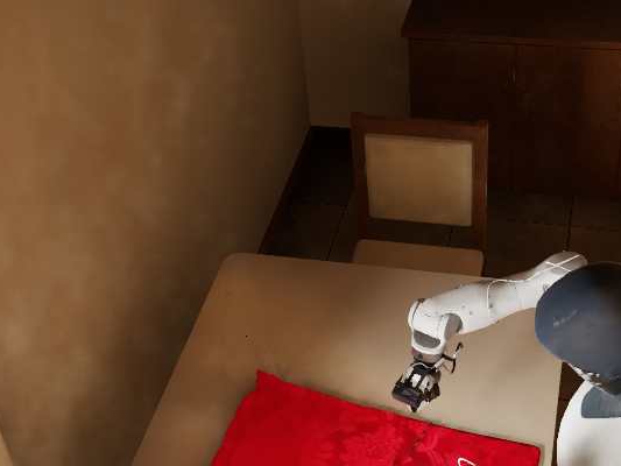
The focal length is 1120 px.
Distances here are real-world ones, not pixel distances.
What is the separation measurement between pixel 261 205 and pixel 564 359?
258.9 centimetres

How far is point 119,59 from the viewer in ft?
9.787

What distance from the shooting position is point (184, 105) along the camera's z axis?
3.486 meters

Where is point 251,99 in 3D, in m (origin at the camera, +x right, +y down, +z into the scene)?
(-0.220, -0.494, 4.148)

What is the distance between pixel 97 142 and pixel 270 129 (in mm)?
1601

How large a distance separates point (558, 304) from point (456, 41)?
2.328 metres

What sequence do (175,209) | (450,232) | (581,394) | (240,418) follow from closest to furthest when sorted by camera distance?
(581,394)
(240,418)
(175,209)
(450,232)

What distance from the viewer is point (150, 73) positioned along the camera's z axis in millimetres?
3201

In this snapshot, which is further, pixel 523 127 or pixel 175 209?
pixel 523 127

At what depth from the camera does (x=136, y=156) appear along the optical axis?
315.9cm

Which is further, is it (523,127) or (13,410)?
(523,127)

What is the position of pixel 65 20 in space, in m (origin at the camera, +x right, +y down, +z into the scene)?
(-0.582, -0.506, 2.666)

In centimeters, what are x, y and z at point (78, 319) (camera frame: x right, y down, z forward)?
(-59.7, 22.4, 288.9)

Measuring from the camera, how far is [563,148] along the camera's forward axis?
4.267m

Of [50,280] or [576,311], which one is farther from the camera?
[50,280]

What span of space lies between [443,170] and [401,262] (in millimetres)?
353

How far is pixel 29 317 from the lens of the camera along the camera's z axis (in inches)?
103.52

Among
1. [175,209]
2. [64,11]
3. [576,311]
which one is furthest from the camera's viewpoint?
[175,209]

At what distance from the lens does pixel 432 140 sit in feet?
11.419

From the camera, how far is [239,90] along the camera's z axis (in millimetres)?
4003

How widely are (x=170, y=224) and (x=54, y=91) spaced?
2.936 feet

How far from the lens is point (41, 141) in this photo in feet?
8.543

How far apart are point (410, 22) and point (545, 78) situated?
0.535m
